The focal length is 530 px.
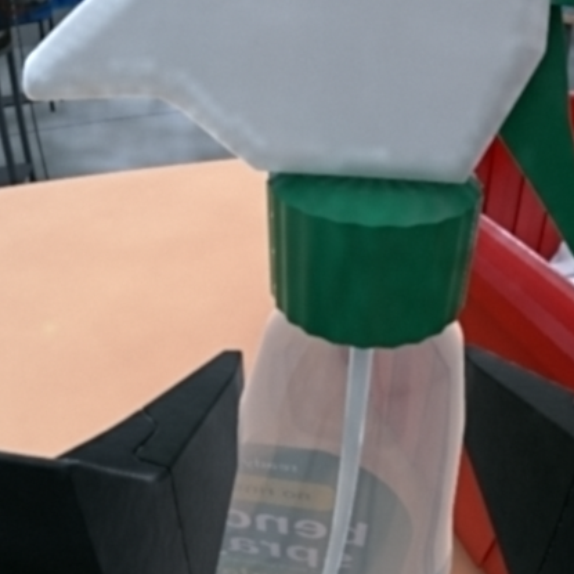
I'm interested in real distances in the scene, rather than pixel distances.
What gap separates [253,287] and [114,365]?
6.46 inches

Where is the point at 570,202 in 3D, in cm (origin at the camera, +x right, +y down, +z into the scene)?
(3.9, -1.1, 6.5)

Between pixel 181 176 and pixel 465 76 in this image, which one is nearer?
pixel 465 76

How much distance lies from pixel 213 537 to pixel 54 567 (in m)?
0.043

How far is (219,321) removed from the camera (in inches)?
18.96

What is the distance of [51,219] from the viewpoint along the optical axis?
0.668 metres

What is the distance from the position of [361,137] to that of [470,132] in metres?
0.013

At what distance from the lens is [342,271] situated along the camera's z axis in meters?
0.066

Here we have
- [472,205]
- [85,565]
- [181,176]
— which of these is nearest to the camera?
[85,565]

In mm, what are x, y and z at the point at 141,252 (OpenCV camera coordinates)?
(-166, -38, 589)

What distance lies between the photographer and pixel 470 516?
269 millimetres

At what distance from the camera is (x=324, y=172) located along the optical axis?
6.6cm

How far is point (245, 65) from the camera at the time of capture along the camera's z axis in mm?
58

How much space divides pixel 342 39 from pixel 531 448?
64 millimetres

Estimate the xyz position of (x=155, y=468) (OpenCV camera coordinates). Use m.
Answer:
(-0.016, 0.022, 0.060)

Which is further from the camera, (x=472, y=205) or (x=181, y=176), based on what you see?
(x=181, y=176)

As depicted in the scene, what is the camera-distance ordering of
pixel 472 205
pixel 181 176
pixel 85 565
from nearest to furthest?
pixel 85 565 → pixel 472 205 → pixel 181 176

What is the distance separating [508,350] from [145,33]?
0.657ft

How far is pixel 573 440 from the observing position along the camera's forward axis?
0.203 feet

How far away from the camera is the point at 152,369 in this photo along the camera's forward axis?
42.7 centimetres

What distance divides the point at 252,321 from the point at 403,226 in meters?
0.424

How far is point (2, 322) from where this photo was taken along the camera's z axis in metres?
0.477

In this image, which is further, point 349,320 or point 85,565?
point 349,320
